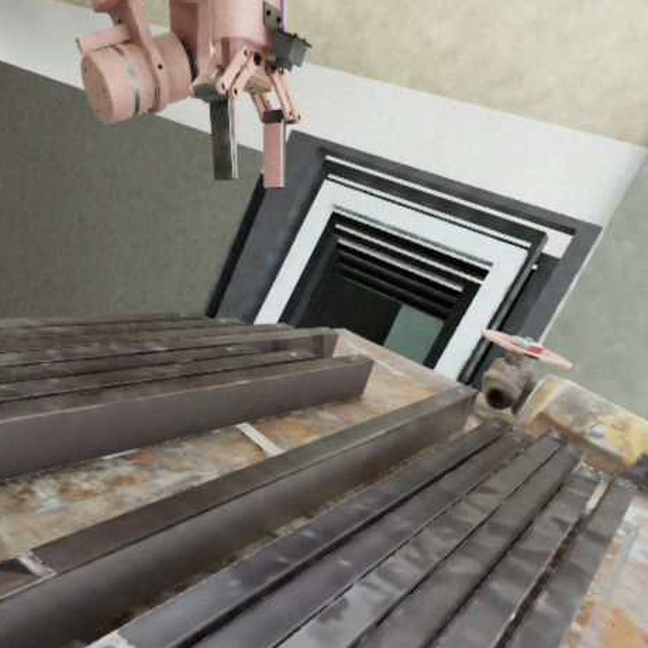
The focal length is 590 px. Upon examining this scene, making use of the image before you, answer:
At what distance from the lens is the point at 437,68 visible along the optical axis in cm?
161.3

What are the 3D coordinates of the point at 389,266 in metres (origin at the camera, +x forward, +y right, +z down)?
(1.520, 0.142, -0.110)

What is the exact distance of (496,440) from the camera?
1.641ft

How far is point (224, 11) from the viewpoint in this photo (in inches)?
22.10

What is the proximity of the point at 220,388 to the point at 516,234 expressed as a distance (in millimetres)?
929

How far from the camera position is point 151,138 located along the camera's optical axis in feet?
5.17

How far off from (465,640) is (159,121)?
5.044ft

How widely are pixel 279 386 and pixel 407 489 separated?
160 mm

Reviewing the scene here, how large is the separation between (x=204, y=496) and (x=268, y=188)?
44.0 cm

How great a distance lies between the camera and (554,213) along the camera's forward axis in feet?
3.77

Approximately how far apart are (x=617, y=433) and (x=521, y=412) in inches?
3.31

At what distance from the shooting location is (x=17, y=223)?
179.6 cm

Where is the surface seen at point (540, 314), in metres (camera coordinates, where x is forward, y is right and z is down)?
(1.116, 0.363, 0.004)

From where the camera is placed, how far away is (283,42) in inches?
22.69

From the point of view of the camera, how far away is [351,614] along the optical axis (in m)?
0.22

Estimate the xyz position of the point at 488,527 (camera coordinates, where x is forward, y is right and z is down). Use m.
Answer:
(0.334, 0.092, 0.118)

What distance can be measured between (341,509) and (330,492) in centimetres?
7.2

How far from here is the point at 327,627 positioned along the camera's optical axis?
211 mm

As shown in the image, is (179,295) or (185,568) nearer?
(185,568)
